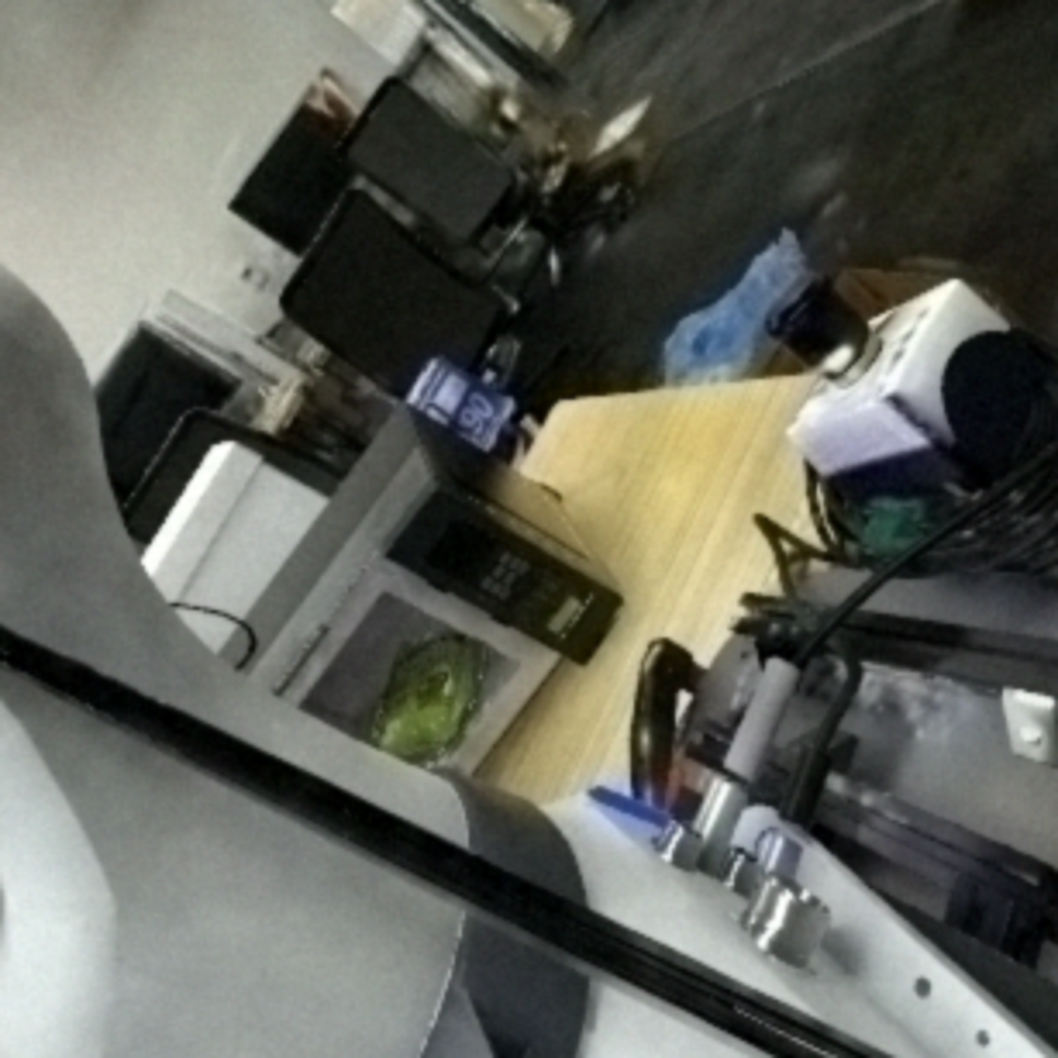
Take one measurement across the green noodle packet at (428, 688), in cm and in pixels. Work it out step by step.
Physical size ≈ 13.0 cm
Edges: (412, 750), (443, 634)
Size in pixels = sqrt((443 - 412)^2 + (750 - 634)^2) = 120 px
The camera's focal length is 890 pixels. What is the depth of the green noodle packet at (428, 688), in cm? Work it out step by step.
Distance from the camera = focal length * physical size / size in pixels = 890 * 13.0 / 120 = 96.4 cm
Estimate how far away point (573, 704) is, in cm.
92.7
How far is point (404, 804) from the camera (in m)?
0.257
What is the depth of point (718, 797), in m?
0.316
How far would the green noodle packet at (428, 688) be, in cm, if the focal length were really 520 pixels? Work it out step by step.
Distance from the camera = focal length * physical size / size in pixels = 520 * 13.0 / 120 = 56.3 cm
